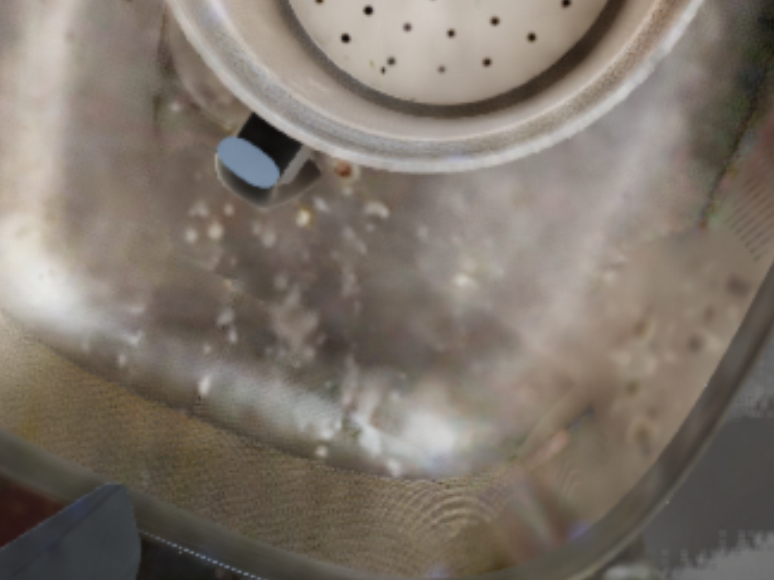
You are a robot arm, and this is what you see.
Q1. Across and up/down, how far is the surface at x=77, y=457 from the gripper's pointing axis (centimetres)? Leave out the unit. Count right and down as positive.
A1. [-14.0, 11.4]

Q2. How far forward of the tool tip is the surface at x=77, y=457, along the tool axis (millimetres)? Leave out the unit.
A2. 138

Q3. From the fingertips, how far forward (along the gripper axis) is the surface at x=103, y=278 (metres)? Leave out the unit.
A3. 0.225

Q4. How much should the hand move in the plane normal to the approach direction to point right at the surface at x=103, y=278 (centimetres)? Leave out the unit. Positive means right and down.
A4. [-16.1, 8.4]

